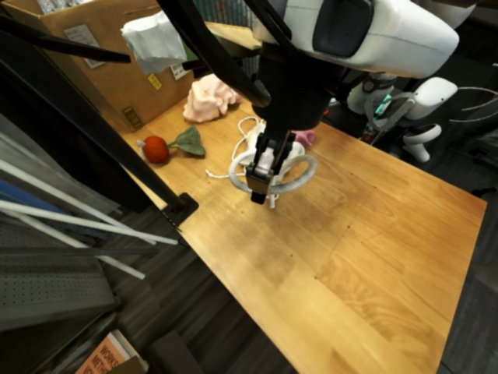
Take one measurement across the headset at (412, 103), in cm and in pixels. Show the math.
True span ≈ 12.2 cm
Endpoints: (408, 91), (419, 122)
Span in the image = √((419 − 408)² + (122 − 91)²) = 33 px
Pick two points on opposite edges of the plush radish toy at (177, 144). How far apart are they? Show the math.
True span ≈ 18.3 cm
Endpoints: (141, 155), (200, 139)
Span in the image = √((200 − 141)² + (155 − 139)²) = 61 px
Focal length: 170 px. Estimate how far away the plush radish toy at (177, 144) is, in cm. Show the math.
Distance = focal length × true span ÷ span in the image = 170 × 18.3 ÷ 61 = 51.0 cm
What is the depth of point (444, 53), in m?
0.09
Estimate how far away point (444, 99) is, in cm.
52.4
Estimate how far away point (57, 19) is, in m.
0.37
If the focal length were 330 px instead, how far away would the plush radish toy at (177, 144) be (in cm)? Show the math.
Distance = focal length × true span ÷ span in the image = 330 × 18.3 ÷ 61 = 99.0 cm
